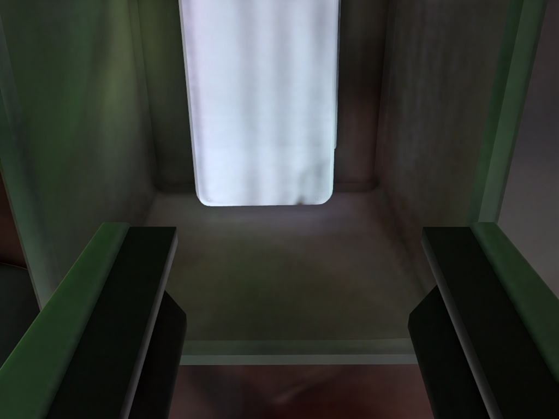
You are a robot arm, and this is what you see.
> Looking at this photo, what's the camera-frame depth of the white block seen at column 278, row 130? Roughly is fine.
approximately 0.25 m
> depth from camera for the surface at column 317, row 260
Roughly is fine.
approximately 0.25 m
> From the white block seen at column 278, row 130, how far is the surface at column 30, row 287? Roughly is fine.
approximately 0.18 m
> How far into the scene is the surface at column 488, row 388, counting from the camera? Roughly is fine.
approximately 0.06 m
